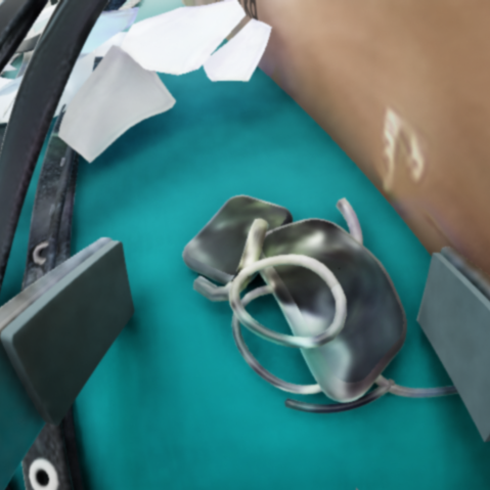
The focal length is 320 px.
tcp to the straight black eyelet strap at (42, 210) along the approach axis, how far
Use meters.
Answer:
0.027
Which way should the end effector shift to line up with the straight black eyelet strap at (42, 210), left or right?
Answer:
left
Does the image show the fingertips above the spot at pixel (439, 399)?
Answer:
Yes
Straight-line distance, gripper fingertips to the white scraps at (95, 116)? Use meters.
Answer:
0.102
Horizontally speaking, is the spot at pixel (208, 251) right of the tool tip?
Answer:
No
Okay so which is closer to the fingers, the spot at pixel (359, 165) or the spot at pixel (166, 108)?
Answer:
spot at pixel (359, 165)
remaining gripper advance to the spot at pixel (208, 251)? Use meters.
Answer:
0.013
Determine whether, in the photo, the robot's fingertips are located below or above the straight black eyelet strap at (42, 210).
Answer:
Below
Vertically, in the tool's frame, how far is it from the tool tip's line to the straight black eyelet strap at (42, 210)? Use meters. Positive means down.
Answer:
-0.014
